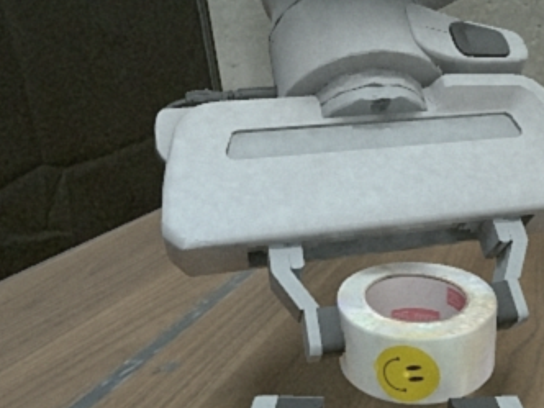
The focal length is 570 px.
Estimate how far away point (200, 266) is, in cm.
24.4
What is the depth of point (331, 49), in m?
0.26
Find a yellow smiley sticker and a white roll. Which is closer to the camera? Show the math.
Yellow smiley sticker: pixel (402, 384), depth ≈ 21.2 cm
White roll: pixel (428, 297), depth ≈ 26.0 cm
Compare the depths: 21.2 < 26.0
Closer: yellow smiley sticker
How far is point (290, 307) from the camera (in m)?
0.24
